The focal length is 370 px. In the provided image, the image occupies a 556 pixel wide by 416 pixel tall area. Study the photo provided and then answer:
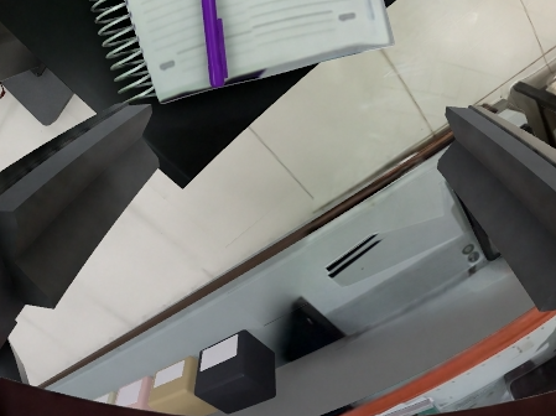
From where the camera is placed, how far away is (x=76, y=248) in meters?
0.064

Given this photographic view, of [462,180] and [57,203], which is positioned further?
[462,180]

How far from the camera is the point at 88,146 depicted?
68mm

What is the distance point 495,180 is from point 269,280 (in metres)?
1.087

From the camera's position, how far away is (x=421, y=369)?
1004mm

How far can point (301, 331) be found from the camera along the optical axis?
1.261m

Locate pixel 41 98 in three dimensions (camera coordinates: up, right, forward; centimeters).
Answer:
(31.4, -69.0, 90.5)

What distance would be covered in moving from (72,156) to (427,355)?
1.180 meters

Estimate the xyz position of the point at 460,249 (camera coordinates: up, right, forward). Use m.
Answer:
(-0.134, 0.581, 1.093)

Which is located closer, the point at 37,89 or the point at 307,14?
the point at 307,14

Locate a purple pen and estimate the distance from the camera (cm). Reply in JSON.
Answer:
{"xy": [211, 30], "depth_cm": 18.7}

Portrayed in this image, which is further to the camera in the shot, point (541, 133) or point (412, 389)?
point (541, 133)

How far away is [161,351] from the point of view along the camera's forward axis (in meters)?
1.318

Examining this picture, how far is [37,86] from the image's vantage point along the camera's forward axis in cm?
88.6

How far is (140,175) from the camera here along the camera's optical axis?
9.5cm

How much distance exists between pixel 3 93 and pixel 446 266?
4.993 feet

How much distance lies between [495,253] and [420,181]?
40.6 cm

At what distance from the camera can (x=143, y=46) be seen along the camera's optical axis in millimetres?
198
